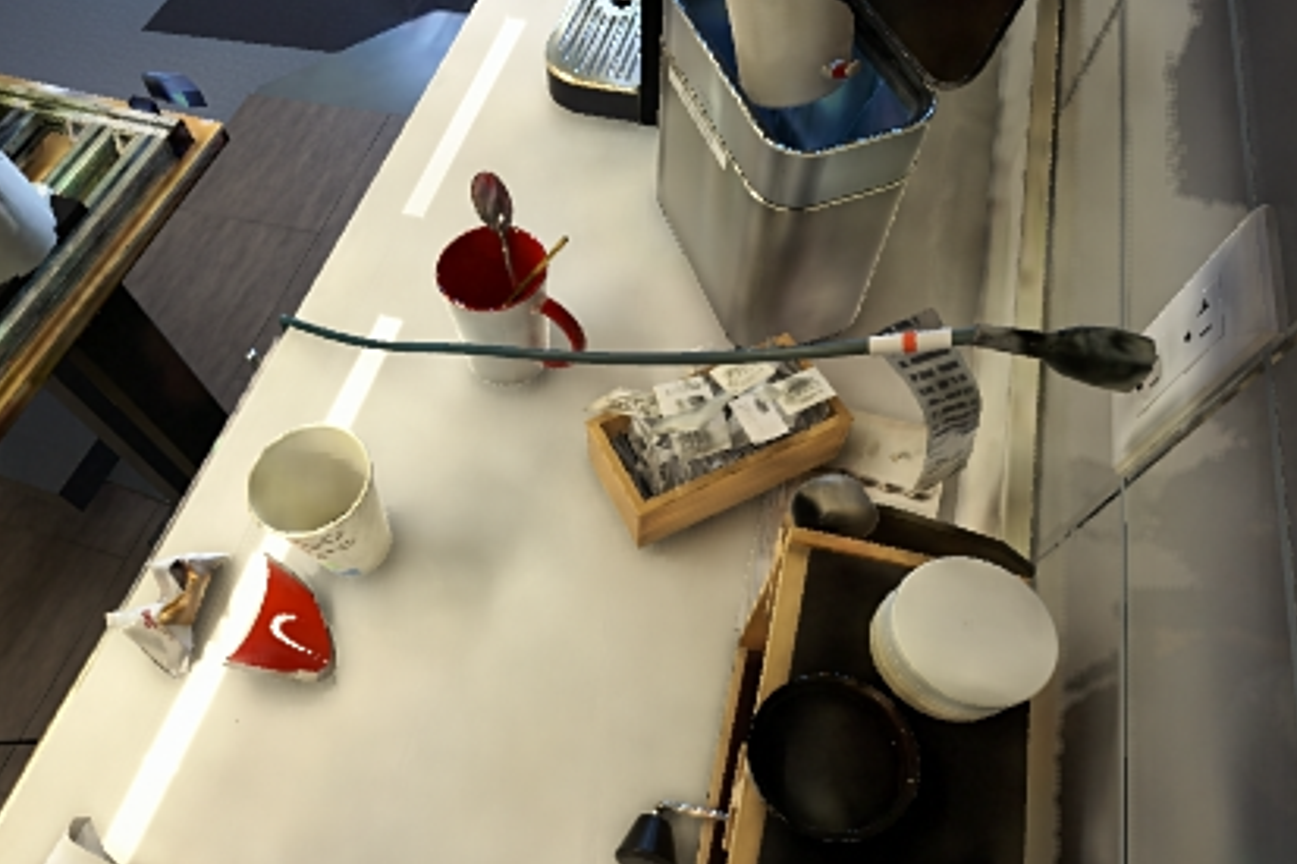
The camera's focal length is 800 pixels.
Measure the width of the shallow round black container at 802,768 from the image. Reply in plain English.

Looks like 0.070 m.

From the camera, how far is the shallow round black container at 802,768? Reply in plain English.

It's 0.354 m away.

Quick one: depth of the silver crumpled wrapper? Reply in plain English.

Depth: 0.601 m.

